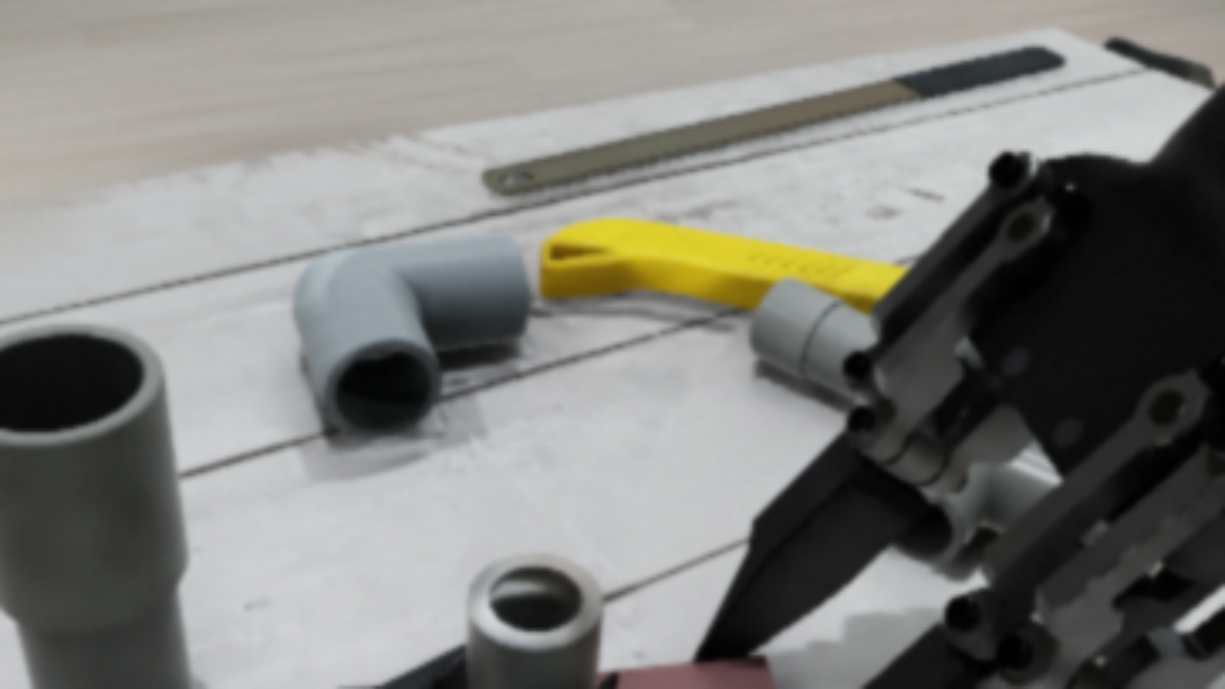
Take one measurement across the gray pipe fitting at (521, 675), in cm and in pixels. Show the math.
True span ≈ 2.2 cm
Edge pixels: (466, 675), (596, 675)
Span in the image = 596 - 466 = 130 px
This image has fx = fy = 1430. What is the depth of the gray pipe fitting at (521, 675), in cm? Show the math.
Distance = focal length · true span / span in the image = 1430 · 2.2 / 130 = 24.2 cm
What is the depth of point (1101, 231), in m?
0.240
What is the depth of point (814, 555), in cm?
27.5
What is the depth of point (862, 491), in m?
0.267
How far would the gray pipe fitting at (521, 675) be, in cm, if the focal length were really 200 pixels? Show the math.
Distance = focal length · true span / span in the image = 200 · 2.2 / 130 = 3.4 cm
